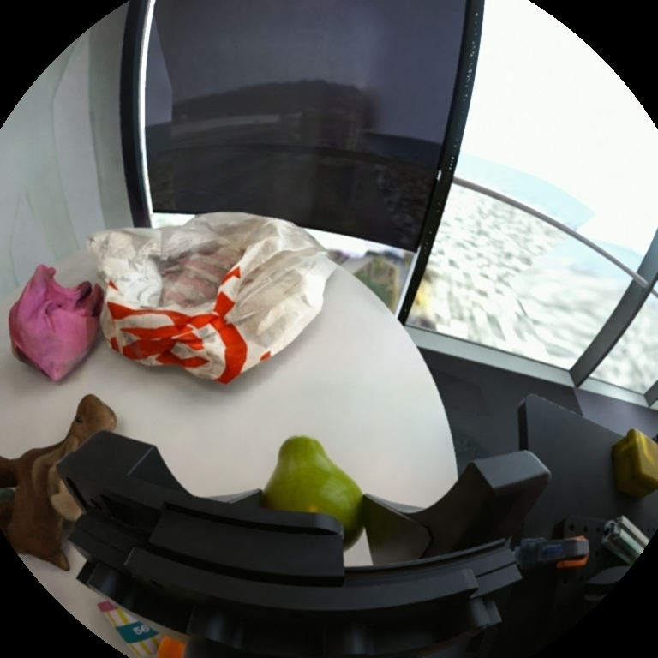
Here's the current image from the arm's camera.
Query: State the up/down offset of the pink bag at (52, 323) from the gripper's pointing line in the gripper frame.
Result: 0.089 m up
Query: Checking alignment with the pink bag at (52, 323): does the arm go left or right?
Result: Left
Query: Determine if the end effector, advanced 0.06 m along its pointing direction, would still be short of the pink bag at (52, 323). True or false?
Result: True
